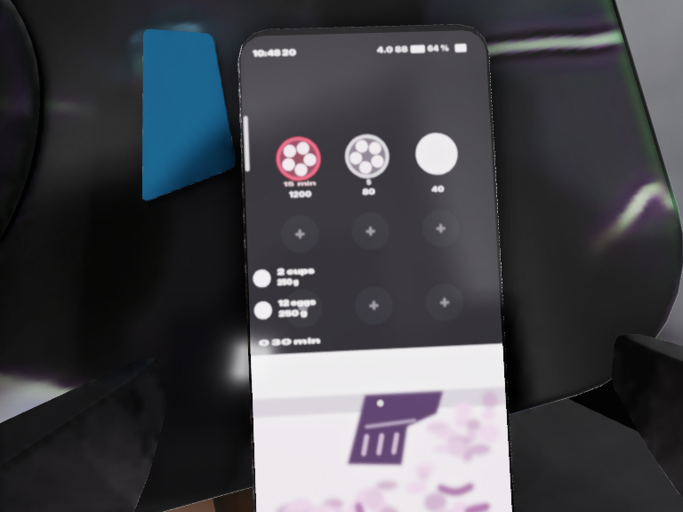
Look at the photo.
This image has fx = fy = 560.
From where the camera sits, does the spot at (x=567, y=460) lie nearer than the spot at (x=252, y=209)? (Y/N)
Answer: N
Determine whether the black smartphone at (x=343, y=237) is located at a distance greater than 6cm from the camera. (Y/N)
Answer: Y
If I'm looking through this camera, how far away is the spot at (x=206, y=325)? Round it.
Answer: 16cm
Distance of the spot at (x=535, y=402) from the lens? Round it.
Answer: 16cm
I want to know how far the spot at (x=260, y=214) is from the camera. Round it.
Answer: 16cm
